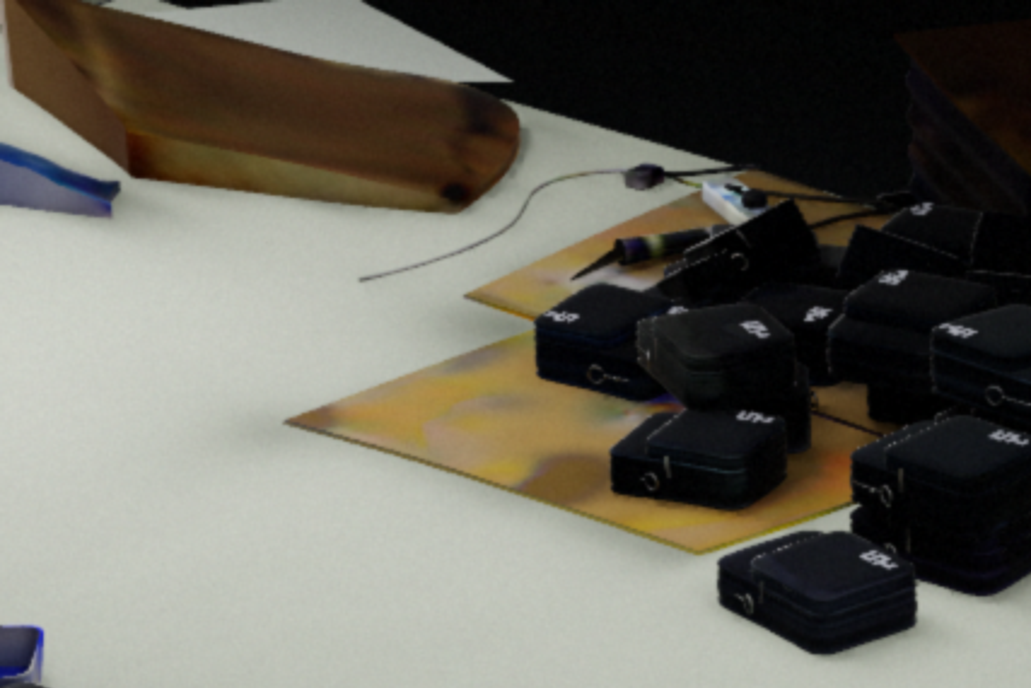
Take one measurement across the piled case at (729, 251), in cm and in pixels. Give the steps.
True size ≈ 7.2 cm
Edges: (720, 231), (748, 288)
Size in the image = sqrt((748 - 720)^2 + (288 - 231)^2) = 64 px
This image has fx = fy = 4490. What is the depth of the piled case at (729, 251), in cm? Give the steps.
Distance from the camera = focal length * true size / size in the image = 4490 * 7.2 / 64 = 505.1 cm
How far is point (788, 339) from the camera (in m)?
4.826
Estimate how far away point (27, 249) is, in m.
5.506
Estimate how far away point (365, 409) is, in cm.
501.1
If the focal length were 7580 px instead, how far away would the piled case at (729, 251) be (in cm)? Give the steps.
Distance from the camera = focal length * true size / size in the image = 7580 * 7.2 / 64 = 852.8 cm
